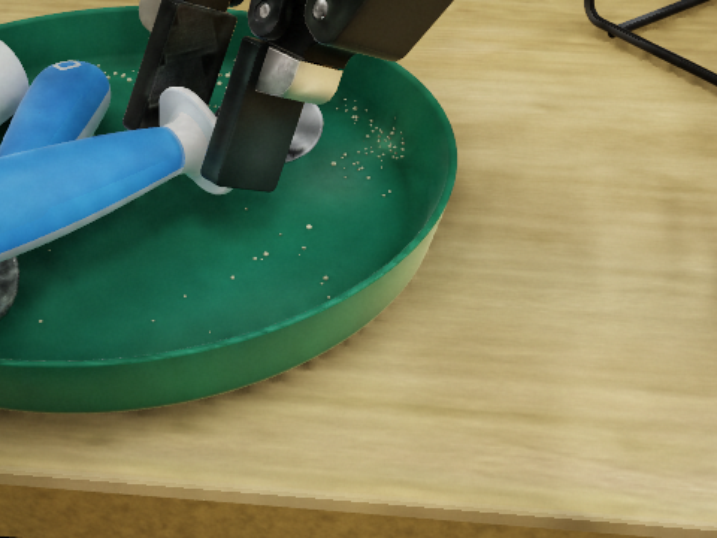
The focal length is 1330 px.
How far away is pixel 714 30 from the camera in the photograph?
18.79 inches

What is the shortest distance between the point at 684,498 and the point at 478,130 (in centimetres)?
16.4

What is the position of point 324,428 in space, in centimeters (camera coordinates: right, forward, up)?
(-0.8, 30.8, -3.7)

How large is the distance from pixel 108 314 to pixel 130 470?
0.052 metres

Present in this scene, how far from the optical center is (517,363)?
0.326 metres

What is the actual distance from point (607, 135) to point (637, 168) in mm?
21

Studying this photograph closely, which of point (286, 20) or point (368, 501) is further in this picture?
point (286, 20)

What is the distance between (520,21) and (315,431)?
228mm

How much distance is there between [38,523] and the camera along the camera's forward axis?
306 millimetres

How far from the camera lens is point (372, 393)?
1.041 ft

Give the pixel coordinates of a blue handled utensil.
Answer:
[53,205]

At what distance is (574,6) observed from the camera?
19.44 inches

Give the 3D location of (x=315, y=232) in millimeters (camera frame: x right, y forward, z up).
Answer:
(-12, 364, 10)

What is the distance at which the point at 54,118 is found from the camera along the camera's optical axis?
379 millimetres

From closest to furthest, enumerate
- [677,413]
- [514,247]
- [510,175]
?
[677,413] < [514,247] < [510,175]

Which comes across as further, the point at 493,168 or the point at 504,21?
the point at 504,21

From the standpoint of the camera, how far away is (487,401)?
1.033 ft

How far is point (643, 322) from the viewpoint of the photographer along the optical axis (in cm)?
33.9
